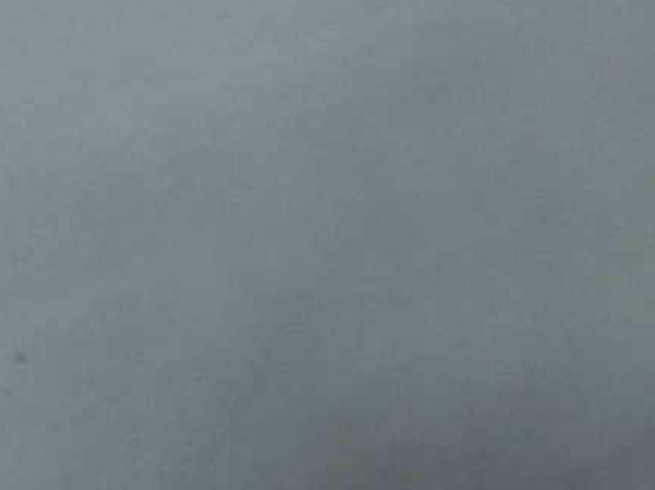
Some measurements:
The distance from the camera to the spot at (492, 432) is 193 mm.
The distance from the camera to the spot at (32, 38) is 223 mm.
The distance from the camera to the spot at (495, 66) is 230 mm.
The distance from the camera to the spot at (580, 368) is 201 mm.
The distance from the camera to the spot at (361, 78) is 226 mm.
